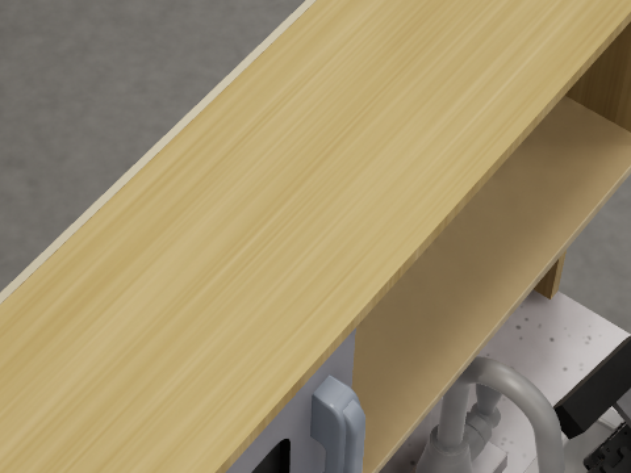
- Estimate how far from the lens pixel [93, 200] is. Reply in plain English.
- 8.0 feet from the camera.
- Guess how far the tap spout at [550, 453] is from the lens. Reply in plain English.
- Its depth is about 4.5 feet.
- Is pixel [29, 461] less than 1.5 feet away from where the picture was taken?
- no
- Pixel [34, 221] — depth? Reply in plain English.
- Maybe 8.0 feet.
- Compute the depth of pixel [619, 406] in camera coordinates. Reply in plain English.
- It's about 4.6 feet away.
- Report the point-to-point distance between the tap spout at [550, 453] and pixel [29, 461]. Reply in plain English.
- Around 1.5 feet.
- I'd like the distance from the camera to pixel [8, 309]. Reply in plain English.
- Maybe 3.5 feet.
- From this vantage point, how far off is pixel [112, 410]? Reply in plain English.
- Depth: 3.4 feet.
